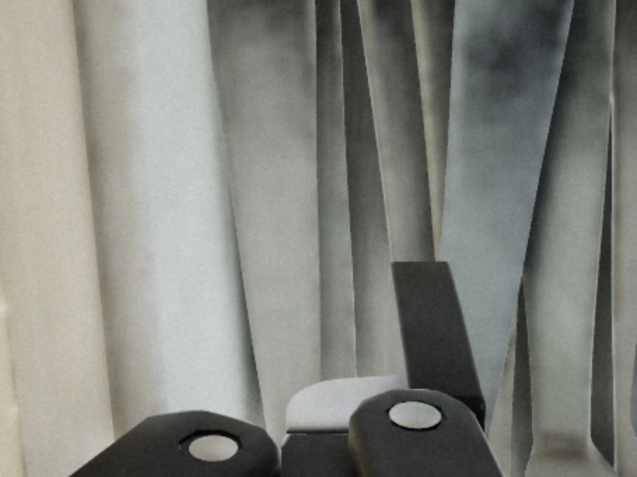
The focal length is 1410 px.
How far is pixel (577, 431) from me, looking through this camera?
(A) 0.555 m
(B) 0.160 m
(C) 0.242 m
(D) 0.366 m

C

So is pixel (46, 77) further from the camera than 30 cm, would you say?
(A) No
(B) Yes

A

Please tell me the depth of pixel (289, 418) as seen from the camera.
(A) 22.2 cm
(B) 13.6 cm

B

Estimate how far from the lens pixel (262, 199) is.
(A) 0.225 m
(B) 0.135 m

A

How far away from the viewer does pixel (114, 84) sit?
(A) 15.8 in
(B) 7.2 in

B

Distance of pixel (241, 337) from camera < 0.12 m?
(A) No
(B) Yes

A

